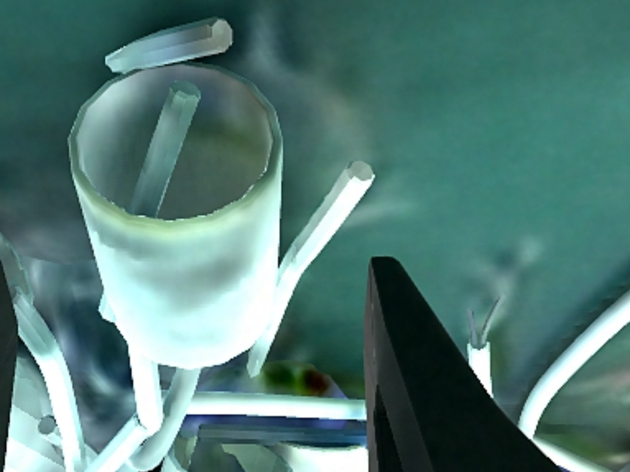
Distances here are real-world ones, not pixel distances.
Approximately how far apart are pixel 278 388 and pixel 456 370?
0.13 meters

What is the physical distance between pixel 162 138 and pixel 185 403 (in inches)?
2.10

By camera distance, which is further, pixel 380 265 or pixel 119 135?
pixel 119 135

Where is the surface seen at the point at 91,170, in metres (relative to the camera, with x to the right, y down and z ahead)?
(-0.030, -0.009, 0.133)

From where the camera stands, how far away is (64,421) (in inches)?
6.88

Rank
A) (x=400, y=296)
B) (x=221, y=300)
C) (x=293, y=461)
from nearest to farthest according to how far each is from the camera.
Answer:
(x=400, y=296) < (x=221, y=300) < (x=293, y=461)

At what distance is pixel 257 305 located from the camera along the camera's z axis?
0.14 m

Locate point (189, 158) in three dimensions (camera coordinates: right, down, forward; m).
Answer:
(-0.019, -0.011, 0.149)

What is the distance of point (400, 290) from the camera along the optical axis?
109 mm

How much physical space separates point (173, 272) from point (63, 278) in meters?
0.06

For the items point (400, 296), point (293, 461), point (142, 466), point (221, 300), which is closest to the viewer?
point (400, 296)

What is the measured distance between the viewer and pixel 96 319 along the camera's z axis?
17.7 centimetres

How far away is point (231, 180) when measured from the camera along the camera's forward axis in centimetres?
15.0

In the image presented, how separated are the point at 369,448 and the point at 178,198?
0.183 ft

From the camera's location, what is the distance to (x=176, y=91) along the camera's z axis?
130mm

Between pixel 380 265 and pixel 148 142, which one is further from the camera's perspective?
pixel 148 142

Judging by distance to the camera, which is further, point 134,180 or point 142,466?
point 142,466

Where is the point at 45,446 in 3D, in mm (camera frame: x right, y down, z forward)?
(-53, 41, 196)

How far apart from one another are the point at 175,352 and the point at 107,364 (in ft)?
0.12

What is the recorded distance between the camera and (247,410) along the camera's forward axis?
0.620 ft

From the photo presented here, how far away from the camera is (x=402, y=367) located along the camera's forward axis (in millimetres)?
94

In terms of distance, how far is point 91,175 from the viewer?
0.13 m

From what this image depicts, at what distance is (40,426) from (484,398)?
0.11 m
